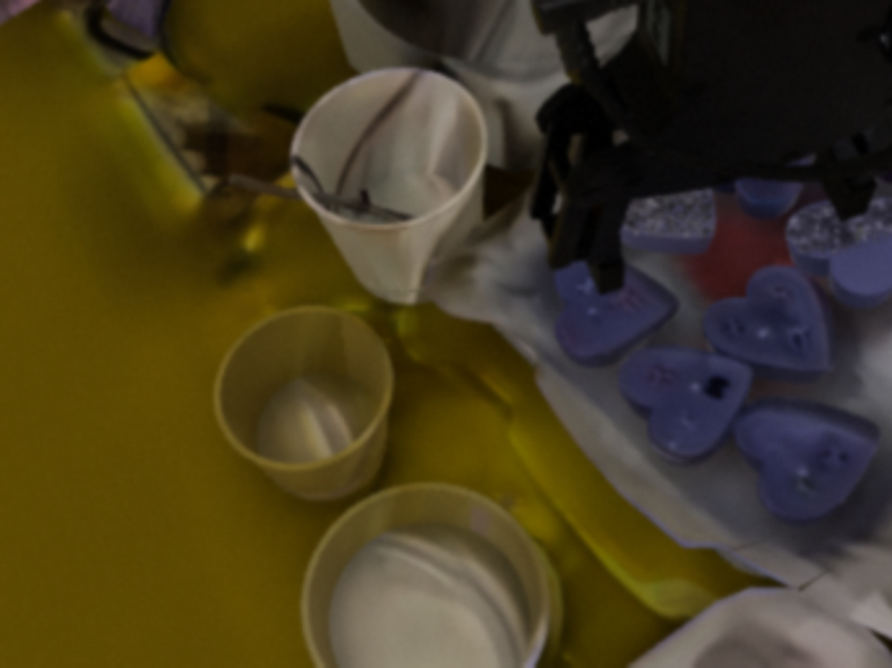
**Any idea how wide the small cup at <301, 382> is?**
Roughly 0.060 m.

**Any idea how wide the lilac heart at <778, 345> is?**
Roughly 0.038 m.

